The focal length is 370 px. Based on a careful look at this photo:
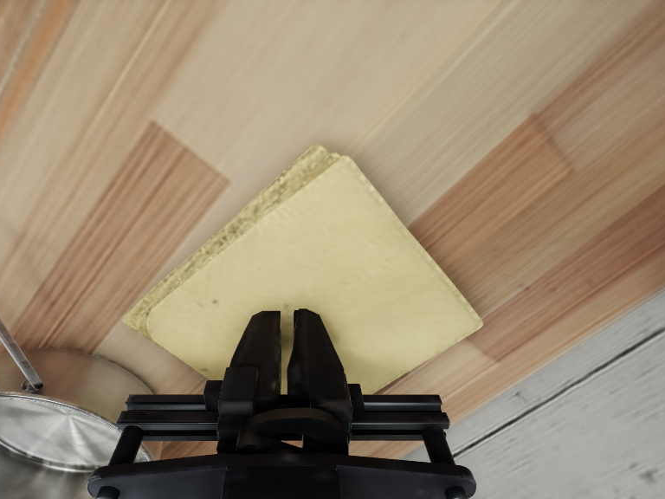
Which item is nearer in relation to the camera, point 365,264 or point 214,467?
point 214,467

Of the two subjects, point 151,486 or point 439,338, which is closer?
point 151,486

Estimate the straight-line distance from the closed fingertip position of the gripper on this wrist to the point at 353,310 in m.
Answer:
0.03

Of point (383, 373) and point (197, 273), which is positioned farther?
point (383, 373)

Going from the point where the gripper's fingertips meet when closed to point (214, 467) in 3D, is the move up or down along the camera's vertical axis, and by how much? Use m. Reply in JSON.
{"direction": "down", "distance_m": 0.023}

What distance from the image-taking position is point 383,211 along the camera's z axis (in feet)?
0.43

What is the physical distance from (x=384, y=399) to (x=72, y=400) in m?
0.11

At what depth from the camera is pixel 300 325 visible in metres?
0.14

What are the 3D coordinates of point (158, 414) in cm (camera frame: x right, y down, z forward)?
(-5.2, 5.0, 10.8)

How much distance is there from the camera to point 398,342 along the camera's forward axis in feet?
0.54

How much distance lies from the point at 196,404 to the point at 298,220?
6.8 cm

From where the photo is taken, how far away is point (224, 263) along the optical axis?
0.13 m

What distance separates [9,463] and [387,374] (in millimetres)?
195

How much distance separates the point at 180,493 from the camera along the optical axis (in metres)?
0.09

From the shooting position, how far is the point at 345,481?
96 millimetres

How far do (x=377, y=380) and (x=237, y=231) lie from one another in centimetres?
9.6

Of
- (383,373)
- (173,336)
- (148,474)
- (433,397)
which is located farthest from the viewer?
(383,373)

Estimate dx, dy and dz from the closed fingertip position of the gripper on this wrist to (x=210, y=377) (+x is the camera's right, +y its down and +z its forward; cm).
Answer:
(-3.5, 2.5, 0.7)

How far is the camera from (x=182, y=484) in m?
0.09

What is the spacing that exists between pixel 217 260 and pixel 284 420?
0.06 metres

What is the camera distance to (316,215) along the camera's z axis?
12.9 cm

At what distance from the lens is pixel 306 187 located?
0.12 meters

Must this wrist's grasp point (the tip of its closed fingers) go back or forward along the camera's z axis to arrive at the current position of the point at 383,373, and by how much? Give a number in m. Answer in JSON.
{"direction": "forward", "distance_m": 0.019}

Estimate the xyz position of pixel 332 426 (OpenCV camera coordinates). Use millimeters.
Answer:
(0, 47, 100)

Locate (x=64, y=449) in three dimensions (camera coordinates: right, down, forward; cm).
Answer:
(-13.9, 10.3, 18.0)

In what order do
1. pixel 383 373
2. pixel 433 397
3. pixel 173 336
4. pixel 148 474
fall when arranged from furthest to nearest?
pixel 383 373 > pixel 173 336 > pixel 433 397 > pixel 148 474

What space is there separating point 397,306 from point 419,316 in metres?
0.01
